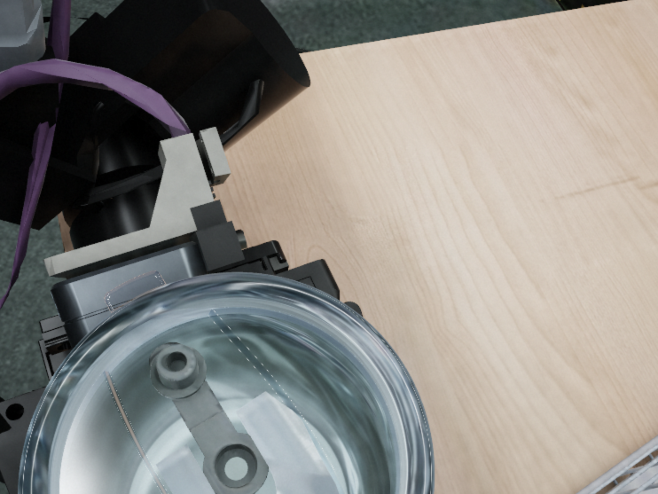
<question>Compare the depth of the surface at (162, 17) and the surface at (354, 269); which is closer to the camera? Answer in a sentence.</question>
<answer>It's the surface at (162, 17).</answer>
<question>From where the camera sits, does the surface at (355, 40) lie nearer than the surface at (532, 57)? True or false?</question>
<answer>false</answer>
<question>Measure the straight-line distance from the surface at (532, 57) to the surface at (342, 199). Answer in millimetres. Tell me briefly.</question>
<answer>Around 192 mm, point to point.</answer>
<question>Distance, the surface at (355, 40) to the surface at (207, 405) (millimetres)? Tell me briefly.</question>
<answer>Somewhere around 1342 mm.</answer>
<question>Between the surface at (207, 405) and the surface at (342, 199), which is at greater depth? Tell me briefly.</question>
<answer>Looks like the surface at (342, 199).</answer>
